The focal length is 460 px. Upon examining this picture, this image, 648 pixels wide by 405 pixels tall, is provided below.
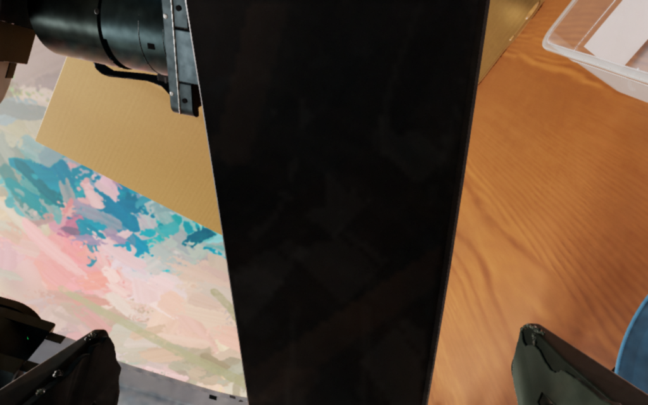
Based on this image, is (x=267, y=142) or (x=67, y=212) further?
(x=67, y=212)

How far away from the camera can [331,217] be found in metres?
0.089

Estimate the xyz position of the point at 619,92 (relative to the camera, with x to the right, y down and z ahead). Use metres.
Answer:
(0.317, -0.119, 0.497)

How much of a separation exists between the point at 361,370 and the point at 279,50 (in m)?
0.077

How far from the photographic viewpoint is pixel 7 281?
101.0 centimetres

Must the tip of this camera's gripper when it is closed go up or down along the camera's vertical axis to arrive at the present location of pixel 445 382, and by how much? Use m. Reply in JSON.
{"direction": "down", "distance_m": 0.166}

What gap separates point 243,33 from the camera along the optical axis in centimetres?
7.2

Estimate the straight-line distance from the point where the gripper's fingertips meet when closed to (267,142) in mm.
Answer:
45

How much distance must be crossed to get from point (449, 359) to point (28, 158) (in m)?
0.837

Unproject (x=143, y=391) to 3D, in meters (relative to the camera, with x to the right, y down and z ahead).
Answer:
(-0.131, 0.137, 0.336)

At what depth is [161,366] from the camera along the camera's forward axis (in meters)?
1.126

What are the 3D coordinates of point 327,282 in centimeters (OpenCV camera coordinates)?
(0.1, 1.7, 9.8)

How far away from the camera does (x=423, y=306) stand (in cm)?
10.1

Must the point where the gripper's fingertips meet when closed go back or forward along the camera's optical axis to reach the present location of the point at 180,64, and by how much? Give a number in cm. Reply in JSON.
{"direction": "forward", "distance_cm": 13.2}

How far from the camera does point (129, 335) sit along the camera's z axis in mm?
1081

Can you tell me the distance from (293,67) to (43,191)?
3.297 feet

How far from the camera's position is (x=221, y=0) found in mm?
70

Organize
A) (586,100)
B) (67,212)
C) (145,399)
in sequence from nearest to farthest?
(145,399) → (586,100) → (67,212)

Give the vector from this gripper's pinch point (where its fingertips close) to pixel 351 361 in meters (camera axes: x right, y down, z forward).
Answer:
(0.009, 0.006, 0.015)

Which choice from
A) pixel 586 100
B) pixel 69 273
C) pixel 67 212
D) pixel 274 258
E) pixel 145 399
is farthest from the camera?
pixel 69 273

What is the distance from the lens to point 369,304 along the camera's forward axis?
0.330ft

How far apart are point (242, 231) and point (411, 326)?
4.4 cm

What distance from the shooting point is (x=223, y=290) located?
102.8cm

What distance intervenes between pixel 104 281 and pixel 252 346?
3.366 feet

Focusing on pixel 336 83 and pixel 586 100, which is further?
pixel 586 100

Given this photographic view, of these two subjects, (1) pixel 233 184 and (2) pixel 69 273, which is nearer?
(1) pixel 233 184
